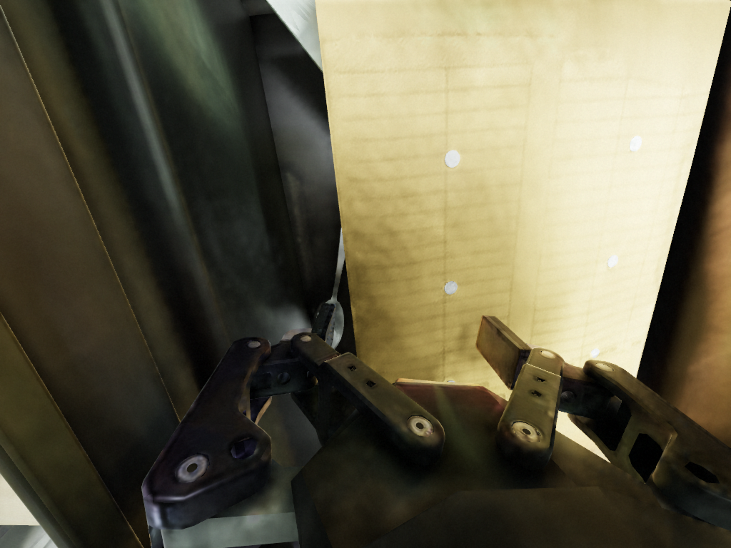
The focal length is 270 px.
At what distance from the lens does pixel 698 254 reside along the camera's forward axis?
195 mm

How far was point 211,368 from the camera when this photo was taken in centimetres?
10.7

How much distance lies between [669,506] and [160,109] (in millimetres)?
180

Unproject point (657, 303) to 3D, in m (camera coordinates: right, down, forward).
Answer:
(0.248, 0.025, 0.226)

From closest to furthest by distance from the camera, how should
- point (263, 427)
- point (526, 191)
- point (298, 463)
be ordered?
point (263, 427), point (526, 191), point (298, 463)

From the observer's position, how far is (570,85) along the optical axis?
14.5 centimetres

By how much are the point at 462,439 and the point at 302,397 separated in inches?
2.48

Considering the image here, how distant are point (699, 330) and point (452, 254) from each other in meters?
0.208

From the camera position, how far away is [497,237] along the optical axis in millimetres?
163

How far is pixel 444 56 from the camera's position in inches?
5.11

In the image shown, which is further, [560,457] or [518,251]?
[518,251]

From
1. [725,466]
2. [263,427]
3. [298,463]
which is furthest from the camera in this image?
[298,463]

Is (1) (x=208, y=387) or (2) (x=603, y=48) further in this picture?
(2) (x=603, y=48)

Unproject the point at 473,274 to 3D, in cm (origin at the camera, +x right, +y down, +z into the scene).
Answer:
(6.8, 0.0, 16.8)

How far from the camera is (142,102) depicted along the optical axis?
0.269 feet

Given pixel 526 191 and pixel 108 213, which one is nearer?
pixel 108 213

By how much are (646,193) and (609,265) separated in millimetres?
51

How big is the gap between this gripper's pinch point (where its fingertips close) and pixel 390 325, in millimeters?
11

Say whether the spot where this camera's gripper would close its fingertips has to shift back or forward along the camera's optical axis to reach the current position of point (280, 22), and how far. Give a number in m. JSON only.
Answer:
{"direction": "forward", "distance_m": 0.037}

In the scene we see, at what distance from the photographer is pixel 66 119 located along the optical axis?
67 mm

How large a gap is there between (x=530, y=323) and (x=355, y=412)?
16.1cm

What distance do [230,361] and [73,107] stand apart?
8.1 cm

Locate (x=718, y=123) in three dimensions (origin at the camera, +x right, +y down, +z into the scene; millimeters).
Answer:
(233, -100, 176)

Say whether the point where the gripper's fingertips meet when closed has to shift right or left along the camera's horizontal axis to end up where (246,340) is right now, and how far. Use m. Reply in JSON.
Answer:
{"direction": "left", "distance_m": 0.069}

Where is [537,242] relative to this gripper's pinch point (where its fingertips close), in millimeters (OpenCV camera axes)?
(86, -47, 3)

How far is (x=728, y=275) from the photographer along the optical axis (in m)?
0.180

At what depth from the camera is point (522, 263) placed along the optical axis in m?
0.172
